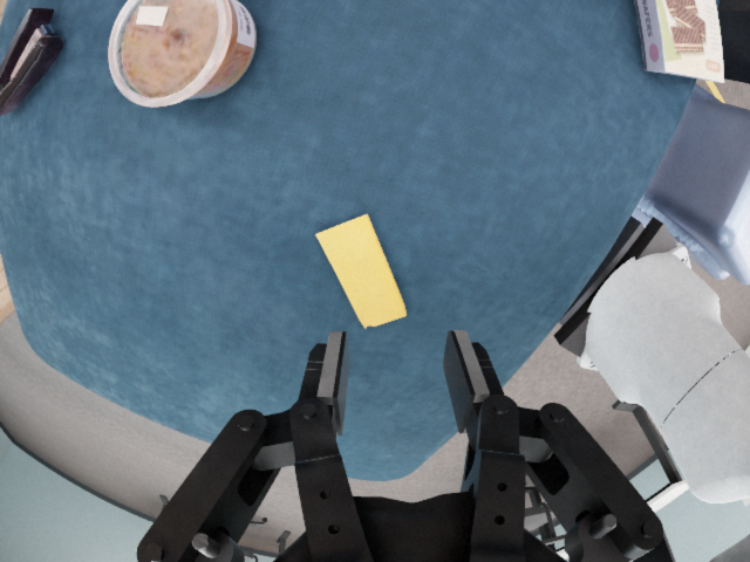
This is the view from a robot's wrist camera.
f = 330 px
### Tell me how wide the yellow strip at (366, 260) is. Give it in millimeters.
It's about 43 mm across.

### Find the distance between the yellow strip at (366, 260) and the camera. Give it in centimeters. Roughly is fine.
Approximately 27 cm.

